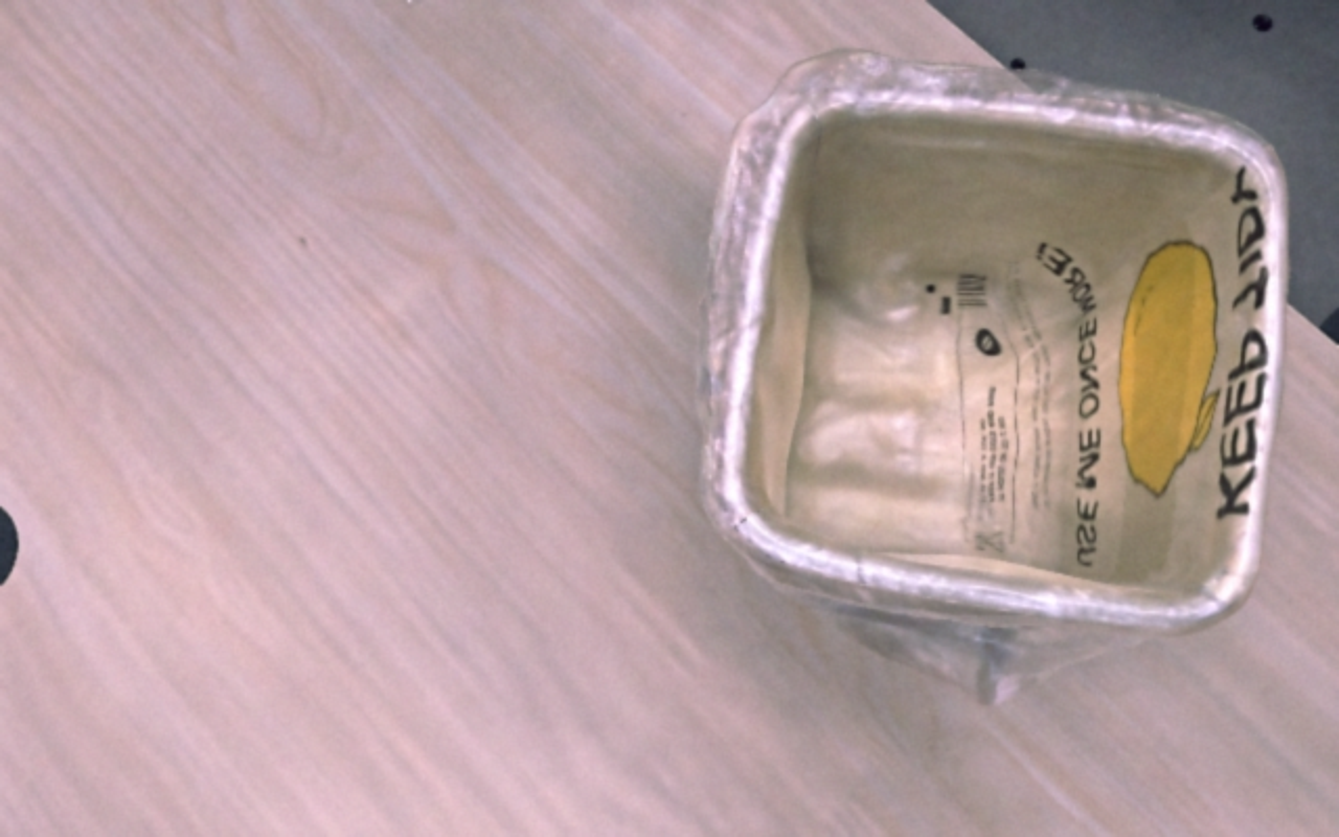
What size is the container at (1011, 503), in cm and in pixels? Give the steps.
True size ≈ 19.9 cm
Edges: (948, 683), (1025, 69)
Apparent size = √((1025 - 948)² + (683 - 69)²) = 619 px
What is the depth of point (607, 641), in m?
0.448
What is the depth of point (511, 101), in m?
0.502
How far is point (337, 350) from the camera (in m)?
0.487
